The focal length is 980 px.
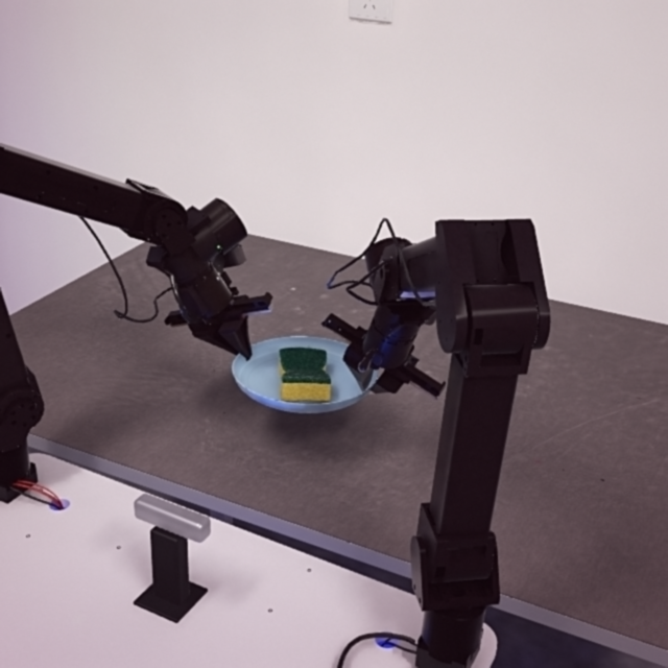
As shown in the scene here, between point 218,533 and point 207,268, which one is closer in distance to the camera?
point 218,533

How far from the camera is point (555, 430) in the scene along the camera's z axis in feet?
4.622

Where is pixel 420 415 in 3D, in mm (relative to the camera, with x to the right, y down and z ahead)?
(126, 120, 1433)

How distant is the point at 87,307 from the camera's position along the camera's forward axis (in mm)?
1720

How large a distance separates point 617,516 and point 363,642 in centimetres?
39.1

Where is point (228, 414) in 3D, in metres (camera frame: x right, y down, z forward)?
(-0.154, 0.117, 1.420)

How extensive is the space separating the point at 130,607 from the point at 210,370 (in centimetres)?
52.2

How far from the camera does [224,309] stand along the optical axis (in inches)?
51.92

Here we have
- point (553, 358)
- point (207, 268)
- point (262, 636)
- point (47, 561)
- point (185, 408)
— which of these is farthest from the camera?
point (553, 358)

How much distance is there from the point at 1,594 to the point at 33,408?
8.89 inches

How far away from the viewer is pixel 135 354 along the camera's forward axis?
1573 millimetres

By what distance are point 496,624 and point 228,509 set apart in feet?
3.528

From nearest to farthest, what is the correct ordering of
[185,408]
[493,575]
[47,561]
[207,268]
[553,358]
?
1. [493,575]
2. [47,561]
3. [207,268]
4. [185,408]
5. [553,358]

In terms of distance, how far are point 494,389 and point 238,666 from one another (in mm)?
404

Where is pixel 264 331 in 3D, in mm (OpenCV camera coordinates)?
(-118, -4, 1658)

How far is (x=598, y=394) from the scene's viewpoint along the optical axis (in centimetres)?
150.5

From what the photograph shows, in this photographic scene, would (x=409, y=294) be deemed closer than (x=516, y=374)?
No

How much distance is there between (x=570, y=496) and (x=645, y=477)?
120 mm

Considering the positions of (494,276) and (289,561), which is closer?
(494,276)

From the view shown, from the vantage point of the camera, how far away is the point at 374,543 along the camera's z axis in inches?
46.25

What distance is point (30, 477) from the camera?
125.7 cm

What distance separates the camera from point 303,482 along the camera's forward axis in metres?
1.279

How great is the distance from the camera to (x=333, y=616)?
1.077m
